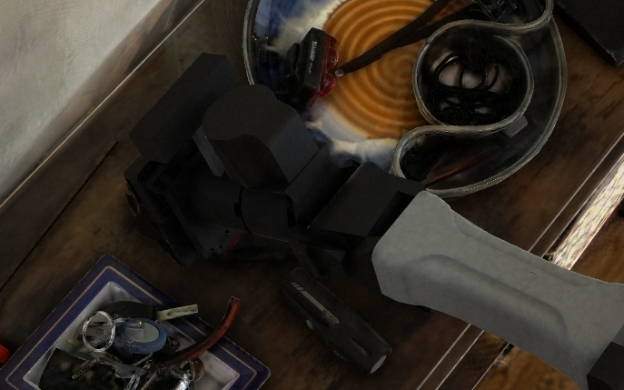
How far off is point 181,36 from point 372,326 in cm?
31.2

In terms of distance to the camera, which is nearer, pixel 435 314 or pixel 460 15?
pixel 435 314

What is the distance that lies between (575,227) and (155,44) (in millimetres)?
590

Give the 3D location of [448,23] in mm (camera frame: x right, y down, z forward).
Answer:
(119, -150, 1585)

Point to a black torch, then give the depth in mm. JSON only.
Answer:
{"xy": [341, 323], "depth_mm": 1430}

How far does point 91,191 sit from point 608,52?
0.464 m

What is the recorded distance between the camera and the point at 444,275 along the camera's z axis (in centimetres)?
120.5

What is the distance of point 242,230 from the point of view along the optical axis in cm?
134.6

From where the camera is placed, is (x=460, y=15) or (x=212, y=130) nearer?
(x=212, y=130)

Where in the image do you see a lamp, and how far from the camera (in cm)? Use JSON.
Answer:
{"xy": [301, 71], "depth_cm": 151.1}

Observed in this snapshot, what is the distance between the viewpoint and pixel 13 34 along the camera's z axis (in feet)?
4.367

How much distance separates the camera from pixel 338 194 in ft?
4.166

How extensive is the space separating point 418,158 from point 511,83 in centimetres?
10.9

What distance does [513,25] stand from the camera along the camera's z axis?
1542mm

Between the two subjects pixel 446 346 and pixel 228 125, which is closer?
pixel 228 125

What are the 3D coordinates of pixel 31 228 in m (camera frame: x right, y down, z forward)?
(-0.229, 0.027, 1.481)

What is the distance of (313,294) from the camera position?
4.728 ft

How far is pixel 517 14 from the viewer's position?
158.8 centimetres

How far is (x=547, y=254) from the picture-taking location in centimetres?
194.2
